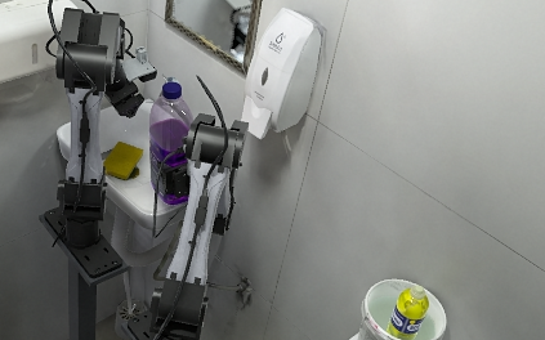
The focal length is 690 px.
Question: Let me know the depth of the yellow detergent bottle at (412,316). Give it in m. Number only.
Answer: 1.35

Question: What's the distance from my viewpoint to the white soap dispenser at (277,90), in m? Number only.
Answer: 1.39

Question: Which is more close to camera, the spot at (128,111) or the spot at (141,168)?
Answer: spot at (128,111)

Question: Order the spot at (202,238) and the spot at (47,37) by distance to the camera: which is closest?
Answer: spot at (202,238)

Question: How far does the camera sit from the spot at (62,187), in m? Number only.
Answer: 1.29

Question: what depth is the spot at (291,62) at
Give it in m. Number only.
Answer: 1.36

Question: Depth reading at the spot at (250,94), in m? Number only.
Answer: 1.44

